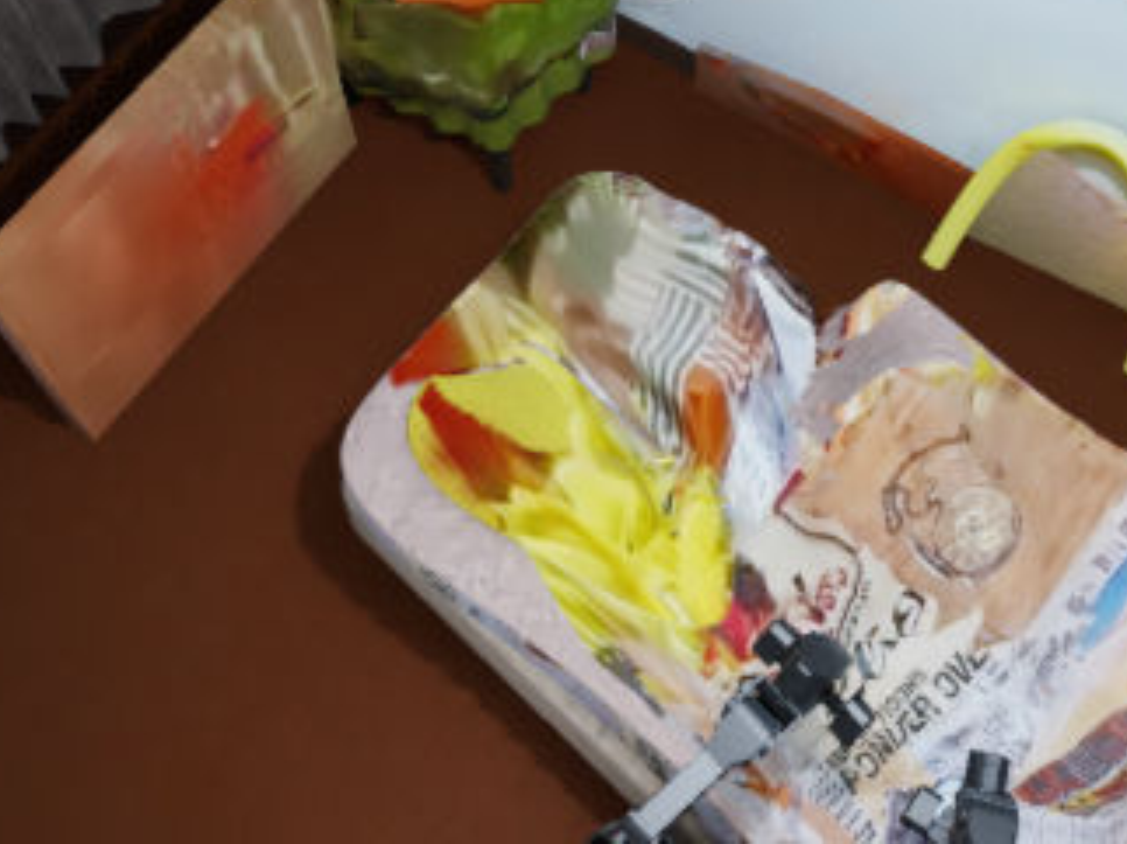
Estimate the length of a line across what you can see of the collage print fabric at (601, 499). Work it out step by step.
Real size ≈ 65.7 cm
Edge pixels: (428, 378), (734, 592)
Size in the image = √((734 - 428)² + (592 - 378)²) = 373 px
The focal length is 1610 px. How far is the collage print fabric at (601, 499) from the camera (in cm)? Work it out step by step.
Distance from the camera = focal length × real size / size in the image = 1610 × 65.7 / 373 = 283.6 cm
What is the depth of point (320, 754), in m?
3.02
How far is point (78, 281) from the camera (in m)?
2.97
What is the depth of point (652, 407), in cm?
288.3
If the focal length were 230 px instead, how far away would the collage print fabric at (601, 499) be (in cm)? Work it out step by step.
Distance from the camera = focal length × real size / size in the image = 230 × 65.7 / 373 = 40.5 cm
